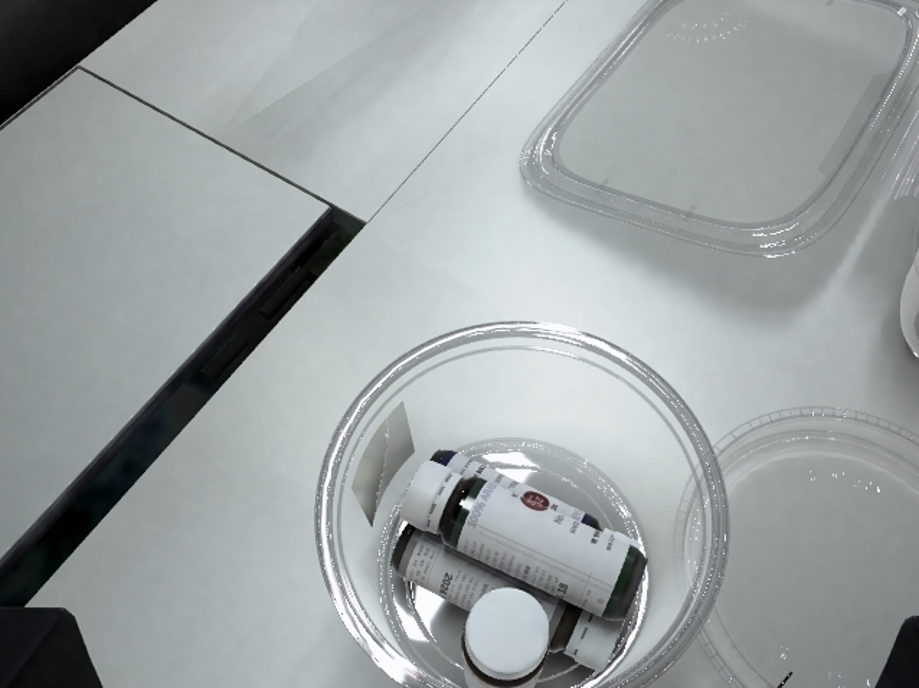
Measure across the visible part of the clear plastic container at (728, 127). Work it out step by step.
Real span ≈ 15.6 cm
Opposite edges: (536, 127), (897, 127)
Span in the image = 897 - 536 = 361 px
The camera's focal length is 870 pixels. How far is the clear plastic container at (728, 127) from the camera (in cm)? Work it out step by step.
Depth = focal length · real span / span in the image = 870 · 15.6 / 361 = 37.6 cm
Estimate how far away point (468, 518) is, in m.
0.270
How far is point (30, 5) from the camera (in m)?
0.417
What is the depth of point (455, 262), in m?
0.371
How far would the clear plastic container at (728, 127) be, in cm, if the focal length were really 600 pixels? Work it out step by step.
Depth = focal length · real span / span in the image = 600 · 15.6 / 361 = 25.9 cm
